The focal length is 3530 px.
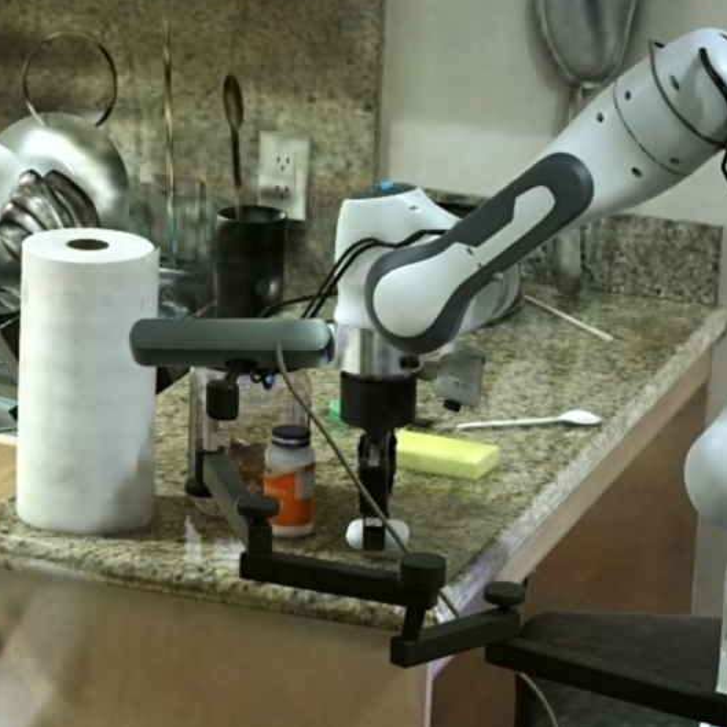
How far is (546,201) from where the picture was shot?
3.19 metres

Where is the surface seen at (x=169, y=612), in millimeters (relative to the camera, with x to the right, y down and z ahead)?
(-190, 244, 3472)

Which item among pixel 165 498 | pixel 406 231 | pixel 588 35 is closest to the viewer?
pixel 406 231

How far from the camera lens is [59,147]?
4506 millimetres

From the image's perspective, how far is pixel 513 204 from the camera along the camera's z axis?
320.4 centimetres

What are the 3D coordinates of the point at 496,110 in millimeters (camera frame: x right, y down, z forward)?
(169, -321, 4479)

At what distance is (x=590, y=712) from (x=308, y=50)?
1.00m

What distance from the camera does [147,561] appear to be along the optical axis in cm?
343.9

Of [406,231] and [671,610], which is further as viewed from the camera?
[671,610]

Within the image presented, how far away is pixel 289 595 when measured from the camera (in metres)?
3.39

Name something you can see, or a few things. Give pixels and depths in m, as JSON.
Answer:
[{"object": "white plastic spoon", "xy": [582, 415], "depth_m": 3.917}, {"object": "white paper towel roll", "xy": [61, 423], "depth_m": 3.463}, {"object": "yellow sponge", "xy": [444, 452], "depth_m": 3.733}]

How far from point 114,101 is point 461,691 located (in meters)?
0.90

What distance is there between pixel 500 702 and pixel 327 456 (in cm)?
98.5

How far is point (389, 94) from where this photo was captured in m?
4.52

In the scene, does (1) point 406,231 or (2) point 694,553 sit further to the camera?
(2) point 694,553

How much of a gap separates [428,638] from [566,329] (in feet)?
5.03

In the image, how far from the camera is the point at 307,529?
3517 millimetres

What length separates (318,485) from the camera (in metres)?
3.68
